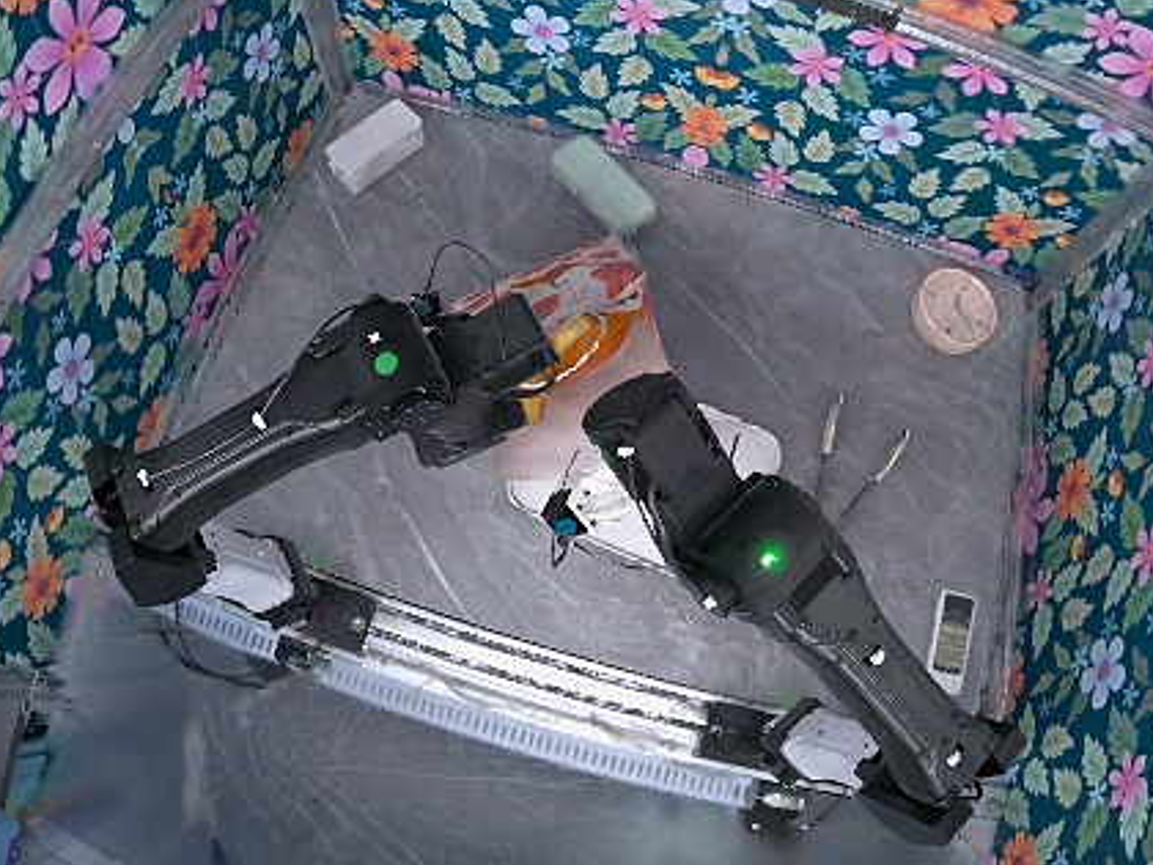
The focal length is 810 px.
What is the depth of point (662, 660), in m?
0.930
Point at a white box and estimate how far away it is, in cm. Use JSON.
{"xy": [369, 135], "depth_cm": 108.6}
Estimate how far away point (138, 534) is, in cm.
45.1
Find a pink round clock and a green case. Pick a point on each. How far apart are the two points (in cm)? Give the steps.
Pink round clock: at (948, 303), depth ≈ 113.1 cm
Green case: at (605, 179), depth ≈ 111.4 cm
Offset across the image ≈ 52.4 cm
Depth offset = 113.1 − 111.4 = 1.7 cm
Total distance = √(offset across the image² + depth offset²) = √(52.4² + 1.7²) = 52.4 cm
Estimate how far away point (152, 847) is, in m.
0.742
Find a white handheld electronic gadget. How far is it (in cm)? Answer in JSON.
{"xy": [964, 605], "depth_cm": 98.0}
